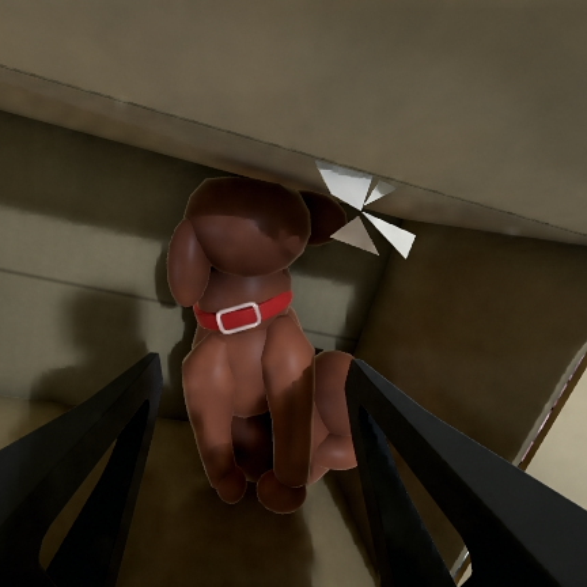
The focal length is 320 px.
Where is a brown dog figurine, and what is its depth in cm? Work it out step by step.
Pixel: (299, 419)
Opposite edges: (253, 178), (270, 510)
Size in the image = √((270 - 253)² + (510 - 178)²) = 332 px
Physical size ≈ 11.9 cm
Depth = focal length × physical size / size in the image = 320 × 11.9 / 332 = 11.5 cm
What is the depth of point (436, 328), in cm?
12.9
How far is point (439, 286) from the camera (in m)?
0.133
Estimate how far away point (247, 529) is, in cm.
13.9
